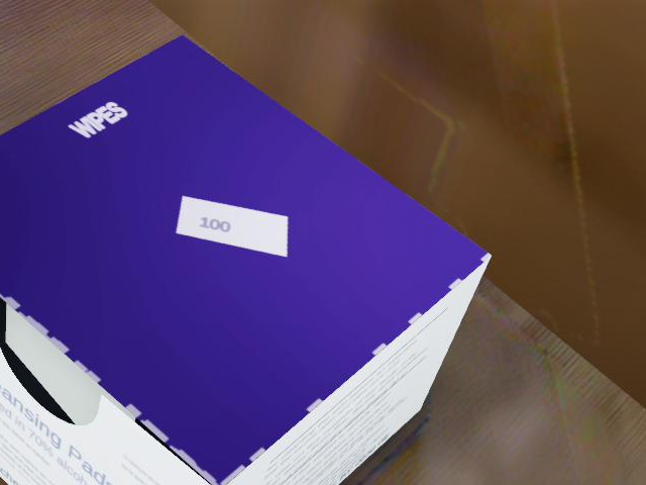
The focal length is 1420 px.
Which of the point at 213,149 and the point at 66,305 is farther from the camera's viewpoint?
the point at 213,149

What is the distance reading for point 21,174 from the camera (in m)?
0.32

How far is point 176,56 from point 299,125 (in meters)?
0.04

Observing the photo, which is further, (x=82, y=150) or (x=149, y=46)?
(x=149, y=46)

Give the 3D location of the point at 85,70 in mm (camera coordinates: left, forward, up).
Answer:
(74, 440, 53)

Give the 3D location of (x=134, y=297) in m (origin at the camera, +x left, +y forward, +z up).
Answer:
(0.040, 0.304, -0.012)

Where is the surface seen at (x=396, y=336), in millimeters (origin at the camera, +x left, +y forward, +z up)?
(-16, 312, -21)

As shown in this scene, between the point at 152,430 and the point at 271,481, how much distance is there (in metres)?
0.04

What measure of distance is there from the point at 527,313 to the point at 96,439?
0.514 feet

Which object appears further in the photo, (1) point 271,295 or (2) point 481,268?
(2) point 481,268

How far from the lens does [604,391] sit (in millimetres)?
400

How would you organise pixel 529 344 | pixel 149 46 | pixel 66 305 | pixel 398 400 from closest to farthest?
1. pixel 66 305
2. pixel 398 400
3. pixel 529 344
4. pixel 149 46

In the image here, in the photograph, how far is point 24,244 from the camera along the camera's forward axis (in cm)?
30.7

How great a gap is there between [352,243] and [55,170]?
7.0 centimetres

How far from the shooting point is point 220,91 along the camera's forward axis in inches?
13.79

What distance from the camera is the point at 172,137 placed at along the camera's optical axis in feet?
1.10

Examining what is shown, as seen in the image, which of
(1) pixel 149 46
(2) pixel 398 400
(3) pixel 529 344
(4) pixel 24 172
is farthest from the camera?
(1) pixel 149 46

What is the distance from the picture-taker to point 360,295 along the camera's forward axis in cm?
31.8

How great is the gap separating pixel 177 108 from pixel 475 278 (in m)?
0.08

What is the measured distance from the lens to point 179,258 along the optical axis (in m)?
0.31

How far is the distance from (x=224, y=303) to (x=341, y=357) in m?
0.03

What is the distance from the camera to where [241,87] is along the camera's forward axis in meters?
0.35

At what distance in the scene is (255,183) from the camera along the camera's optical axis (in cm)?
33.3
